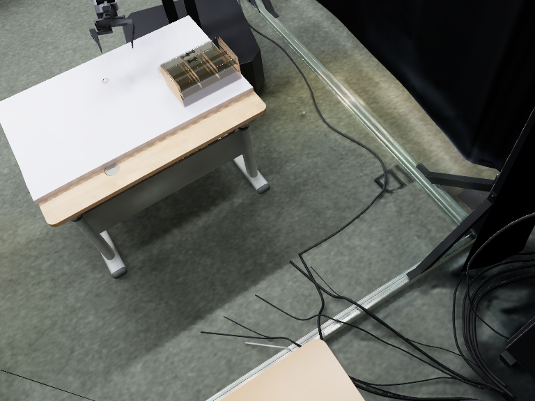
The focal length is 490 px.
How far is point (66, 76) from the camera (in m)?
1.81
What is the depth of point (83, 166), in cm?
158.0
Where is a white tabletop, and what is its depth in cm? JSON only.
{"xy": [67, 130], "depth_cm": 166.9}
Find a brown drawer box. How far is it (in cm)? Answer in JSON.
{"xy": [200, 69], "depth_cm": 163.6}
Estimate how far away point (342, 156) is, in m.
2.27
